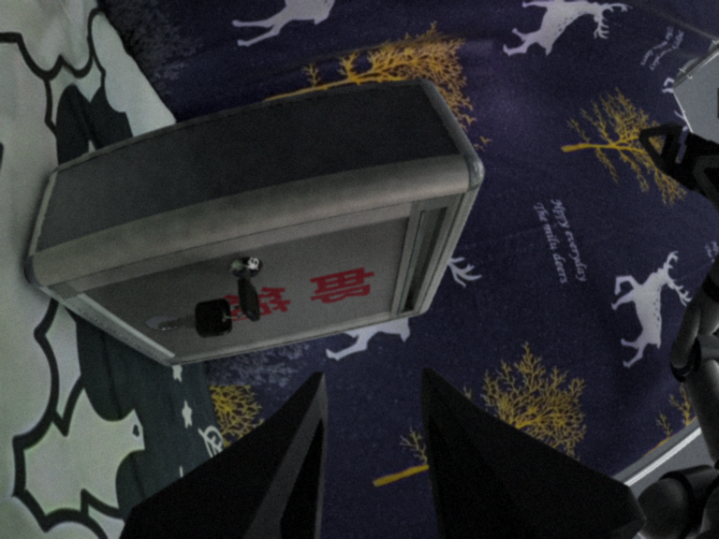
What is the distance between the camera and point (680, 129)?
0.316m

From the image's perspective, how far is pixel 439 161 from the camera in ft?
0.612

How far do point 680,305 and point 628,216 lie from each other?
0.213 meters

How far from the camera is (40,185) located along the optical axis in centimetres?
19.0

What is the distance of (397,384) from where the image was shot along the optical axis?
0.492 m

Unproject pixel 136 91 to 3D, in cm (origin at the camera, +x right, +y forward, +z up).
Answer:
(-27.8, 37.0, 22.2)

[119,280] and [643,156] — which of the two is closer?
[119,280]

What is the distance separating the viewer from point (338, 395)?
484 mm

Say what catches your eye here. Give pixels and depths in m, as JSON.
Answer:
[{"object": "dark grey keys", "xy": [206, 310], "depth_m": 0.203}, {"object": "silver metal mailbox", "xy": [394, 192], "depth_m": 0.185}]

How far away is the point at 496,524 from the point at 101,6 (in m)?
0.490

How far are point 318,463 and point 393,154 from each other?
0.499 feet

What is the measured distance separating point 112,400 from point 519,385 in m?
0.512

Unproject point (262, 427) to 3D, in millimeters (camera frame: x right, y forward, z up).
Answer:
(-20, 71, -33)

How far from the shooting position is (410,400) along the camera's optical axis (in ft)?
1.606

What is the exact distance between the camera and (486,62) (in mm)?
610

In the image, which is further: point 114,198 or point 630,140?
point 630,140

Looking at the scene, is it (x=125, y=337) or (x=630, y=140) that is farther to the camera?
(x=630, y=140)

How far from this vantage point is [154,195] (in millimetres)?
179
